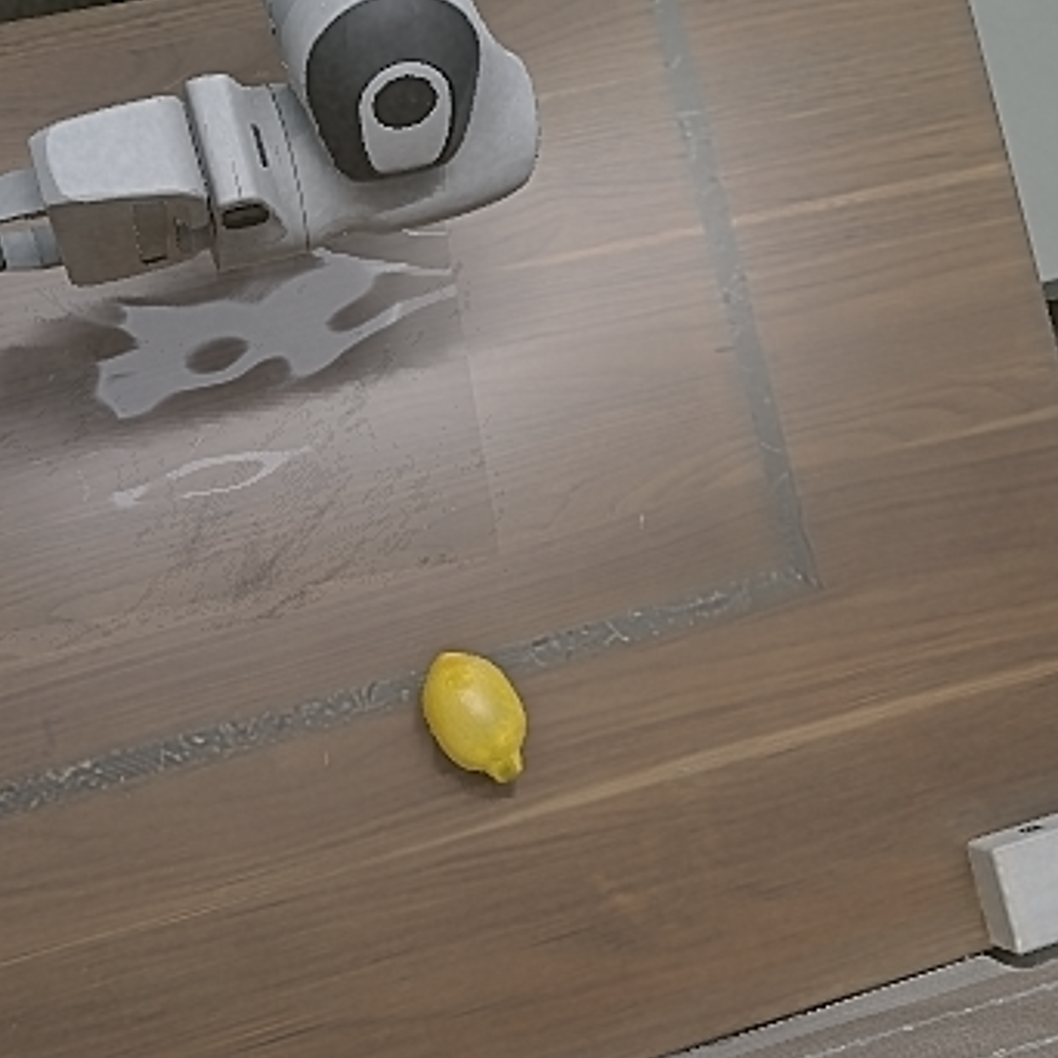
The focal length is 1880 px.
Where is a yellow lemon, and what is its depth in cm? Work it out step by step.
Location: (484, 740)
Edges: (474, 656), (474, 769)
Apparent span = 769 - 656 = 113 px
Physical span ≈ 6.9 cm
Depth = focal length × physical span / apparent span = 1880 × 6.9 / 113 = 114.8 cm
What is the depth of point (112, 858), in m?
1.150
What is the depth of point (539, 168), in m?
1.242
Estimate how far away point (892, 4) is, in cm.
130.3
